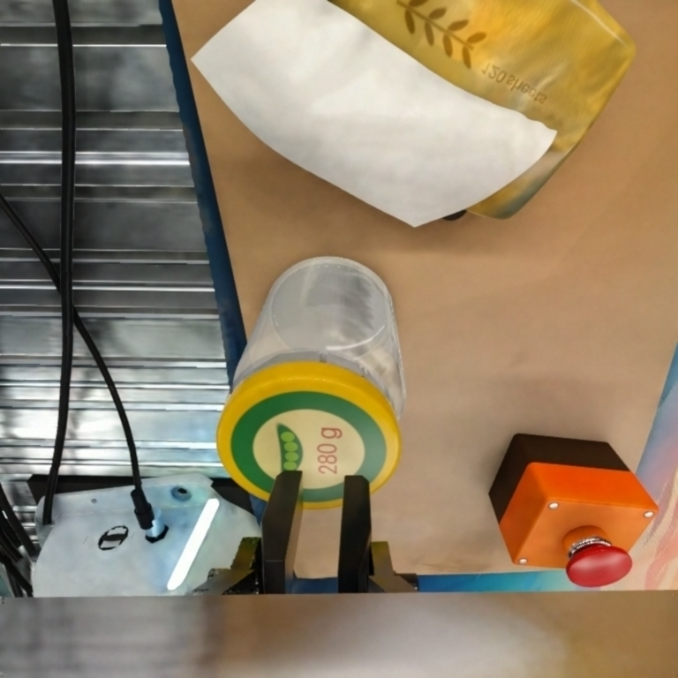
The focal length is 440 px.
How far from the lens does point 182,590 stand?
0.311 metres

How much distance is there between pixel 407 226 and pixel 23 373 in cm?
30.0

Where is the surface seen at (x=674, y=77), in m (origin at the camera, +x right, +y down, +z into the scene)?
(0.166, -0.129, 0.216)

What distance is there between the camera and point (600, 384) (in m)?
0.308

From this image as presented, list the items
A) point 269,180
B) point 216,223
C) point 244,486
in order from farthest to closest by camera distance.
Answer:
point 216,223 > point 269,180 > point 244,486

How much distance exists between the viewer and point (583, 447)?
32.4 centimetres

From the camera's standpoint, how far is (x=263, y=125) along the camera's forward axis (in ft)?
0.607

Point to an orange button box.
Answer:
[548,478]

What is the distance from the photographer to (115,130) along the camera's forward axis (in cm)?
24.8

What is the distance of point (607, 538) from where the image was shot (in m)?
0.283

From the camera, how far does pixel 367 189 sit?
205 mm

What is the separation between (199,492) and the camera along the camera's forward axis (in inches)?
14.55

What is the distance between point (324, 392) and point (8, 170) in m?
0.249

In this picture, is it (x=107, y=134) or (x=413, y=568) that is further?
(x=413, y=568)

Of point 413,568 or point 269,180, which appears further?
point 413,568

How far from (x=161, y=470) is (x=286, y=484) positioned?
265 mm

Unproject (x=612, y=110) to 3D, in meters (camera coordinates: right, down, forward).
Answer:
(0.140, -0.117, 0.224)

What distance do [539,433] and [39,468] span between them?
41.2 cm
